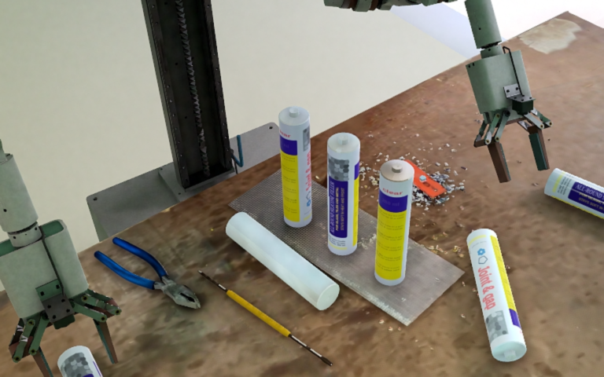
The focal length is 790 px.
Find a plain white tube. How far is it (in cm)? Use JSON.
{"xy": [299, 280], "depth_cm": 118.7}
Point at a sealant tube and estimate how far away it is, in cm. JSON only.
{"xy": [557, 185], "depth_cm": 131.8}
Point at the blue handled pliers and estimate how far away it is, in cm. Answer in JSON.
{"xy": [185, 298], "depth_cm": 120.4}
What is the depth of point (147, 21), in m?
1.658
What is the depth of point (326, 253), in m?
1.274
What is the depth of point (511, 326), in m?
1.102
